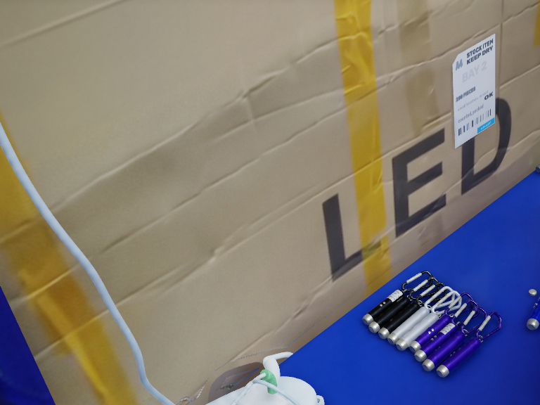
**Question:** Find the distance between the purple pen light @ x=443, y=334 and the white cable @ x=48, y=214. I need it in cm. A rough figure will do.
**Answer:** about 52cm

**Question:** Along the viewing direction, how far away is the white pen light @ x=420, y=316? I need it in cm. A rough figure will do.
**Answer:** about 85cm

**Question:** Guess how far the point at x=118, y=384 is from the lens. I need it in cm. A rough figure will do.
**Answer:** about 70cm

**Question:** What is the Euclidean distance between the point at x=24, y=377 and the white pen light @ x=420, y=316? I need it in cm. A rough figure will do.
**Answer:** about 46cm

**Question:** I want to know how far the black pen light @ x=397, y=322 is from the point at x=415, y=117. I need it in cm. A rough figure will do.
**Answer:** about 25cm

**Question:** how about the point at x=440, y=179, is it farther than 200cm from the camera
**Answer:** no

**Question:** Let me know the depth of the purple pen light @ x=443, y=334. I need it in cm. A rough figure will do.
**Answer:** about 82cm

